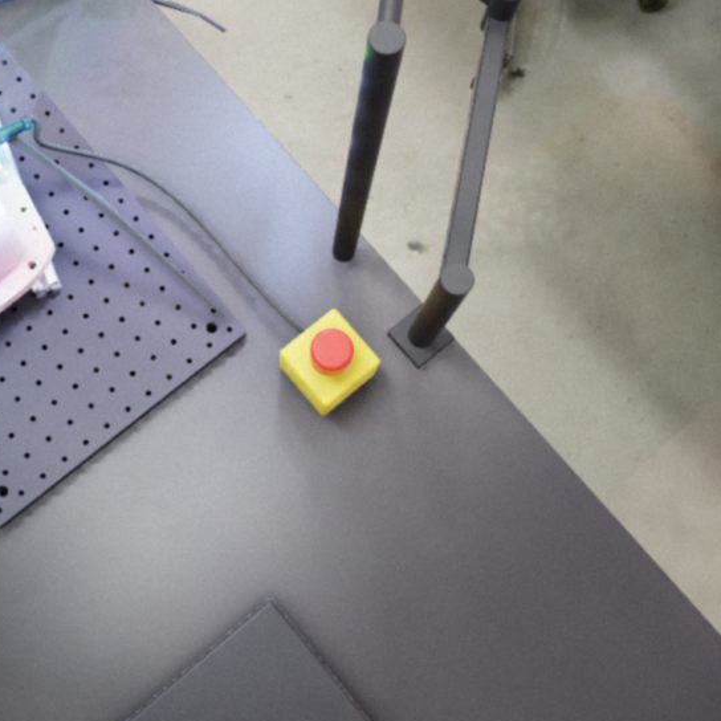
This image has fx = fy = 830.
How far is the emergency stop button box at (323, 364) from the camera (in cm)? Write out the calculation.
Real size ≈ 7.8 cm
Edges: (298, 387), (358, 335)
Size in pixels = sqrt((358 - 298)^2 + (387 - 335)^2) = 79 px
Distance = focal length * real size / size in pixels = 830 * 7.8 / 79 = 81.9 cm
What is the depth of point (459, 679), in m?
0.783
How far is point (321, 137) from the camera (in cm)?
176.4
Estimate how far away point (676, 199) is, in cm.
175.4
